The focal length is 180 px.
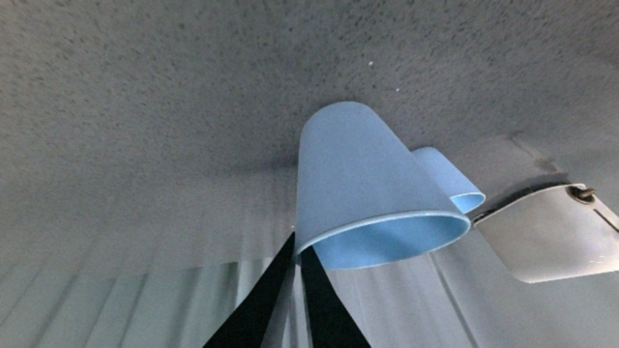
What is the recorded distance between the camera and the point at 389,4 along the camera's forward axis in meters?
0.131

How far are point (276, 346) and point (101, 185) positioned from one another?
0.321 m

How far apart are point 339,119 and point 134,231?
1.500 ft

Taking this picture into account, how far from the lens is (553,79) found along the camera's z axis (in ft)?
0.649

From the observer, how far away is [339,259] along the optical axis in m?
0.119

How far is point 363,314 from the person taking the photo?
55.8 centimetres

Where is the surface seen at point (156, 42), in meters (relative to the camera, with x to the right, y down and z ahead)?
(-0.110, -0.095, 0.132)

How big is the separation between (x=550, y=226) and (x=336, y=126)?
56.1 centimetres

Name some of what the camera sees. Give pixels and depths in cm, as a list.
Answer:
- cream white toaster (547, 217): 37.7 cm
- blue cup (353, 214): 6.2 cm

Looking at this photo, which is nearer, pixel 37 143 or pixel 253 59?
pixel 253 59

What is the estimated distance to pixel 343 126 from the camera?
0.096m

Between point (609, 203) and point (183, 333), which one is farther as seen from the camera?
point (609, 203)

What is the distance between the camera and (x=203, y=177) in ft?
0.835

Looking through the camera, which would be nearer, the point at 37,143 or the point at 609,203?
the point at 37,143

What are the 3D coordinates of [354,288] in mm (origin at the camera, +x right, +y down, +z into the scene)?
(144, 368, 592)

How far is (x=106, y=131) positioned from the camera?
0.600 ft

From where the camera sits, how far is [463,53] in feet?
0.541

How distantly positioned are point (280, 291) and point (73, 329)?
94.4 centimetres
